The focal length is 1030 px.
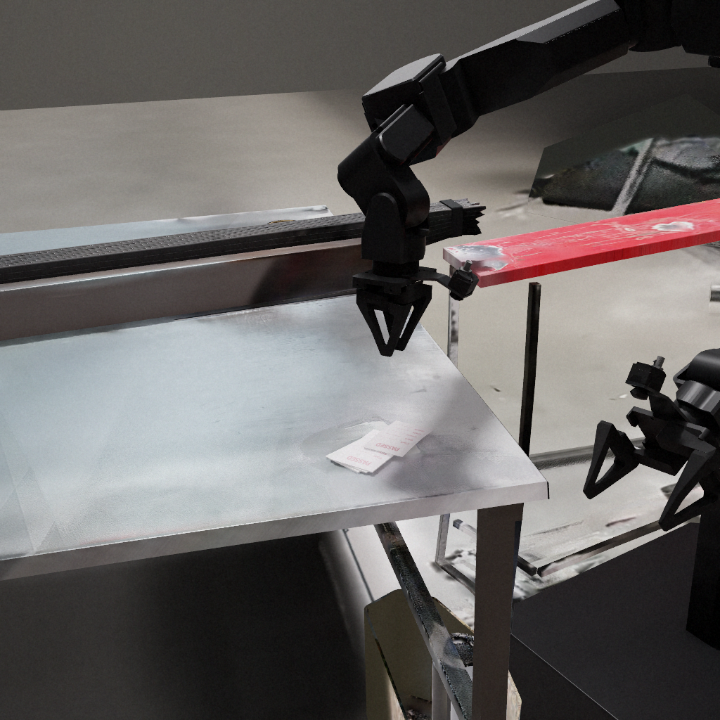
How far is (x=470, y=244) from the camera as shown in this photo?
208.7 centimetres

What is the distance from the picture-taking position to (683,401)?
1.041 m

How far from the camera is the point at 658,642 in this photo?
70.99 inches

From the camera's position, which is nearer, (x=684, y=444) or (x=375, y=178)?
(x=684, y=444)

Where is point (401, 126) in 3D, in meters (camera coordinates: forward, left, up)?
(1.243, -0.051, 0.281)

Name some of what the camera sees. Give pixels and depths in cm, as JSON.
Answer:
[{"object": "paper label", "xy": [394, 441], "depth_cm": 130.4}, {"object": "metal guide bar", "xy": [127, 303], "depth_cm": 170.7}]

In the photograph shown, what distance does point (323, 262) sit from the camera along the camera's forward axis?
1.801 metres

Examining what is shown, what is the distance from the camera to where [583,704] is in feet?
5.576

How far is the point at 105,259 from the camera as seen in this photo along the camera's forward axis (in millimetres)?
1705

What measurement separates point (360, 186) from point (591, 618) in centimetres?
103.2

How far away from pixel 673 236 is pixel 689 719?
3.128ft

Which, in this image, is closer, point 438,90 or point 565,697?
point 438,90

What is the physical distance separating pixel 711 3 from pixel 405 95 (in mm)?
419

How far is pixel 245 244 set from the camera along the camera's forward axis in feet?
5.845

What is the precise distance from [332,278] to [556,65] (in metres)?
0.578

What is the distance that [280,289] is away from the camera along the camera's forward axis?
5.879 feet

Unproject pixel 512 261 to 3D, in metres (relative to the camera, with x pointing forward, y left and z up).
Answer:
(1.984, -0.295, 0.190)

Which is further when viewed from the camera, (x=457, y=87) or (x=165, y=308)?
(x=165, y=308)
